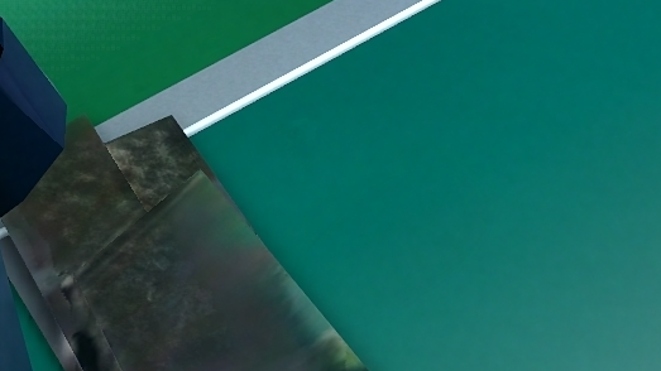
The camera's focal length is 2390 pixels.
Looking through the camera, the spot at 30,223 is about 4.6 ft away.
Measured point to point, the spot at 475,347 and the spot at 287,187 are 0.5 ft apart.
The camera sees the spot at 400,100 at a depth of 4.9 ft.
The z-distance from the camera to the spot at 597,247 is 4.6 ft.
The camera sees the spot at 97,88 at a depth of 5.0 ft.
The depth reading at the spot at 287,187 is 4.8 ft.
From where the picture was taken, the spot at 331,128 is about 4.9 ft away.
